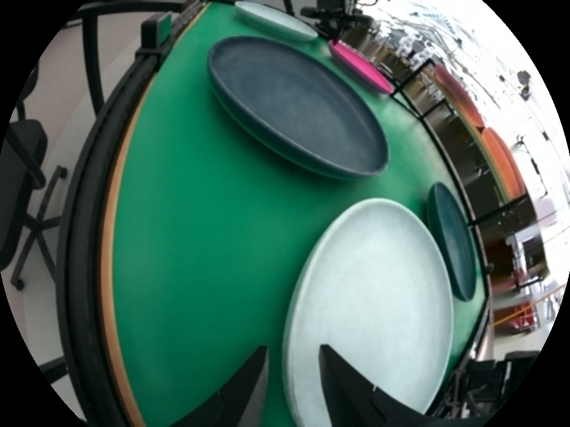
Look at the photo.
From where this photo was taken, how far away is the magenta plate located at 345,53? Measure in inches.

16 inches.

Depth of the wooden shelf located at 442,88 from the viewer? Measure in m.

0.31 meters.

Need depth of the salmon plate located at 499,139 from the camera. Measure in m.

0.23 meters.

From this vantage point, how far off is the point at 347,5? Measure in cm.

24 centimeters.

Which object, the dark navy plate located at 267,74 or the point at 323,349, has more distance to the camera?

The dark navy plate located at 267,74.

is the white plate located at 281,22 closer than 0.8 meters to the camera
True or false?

True.

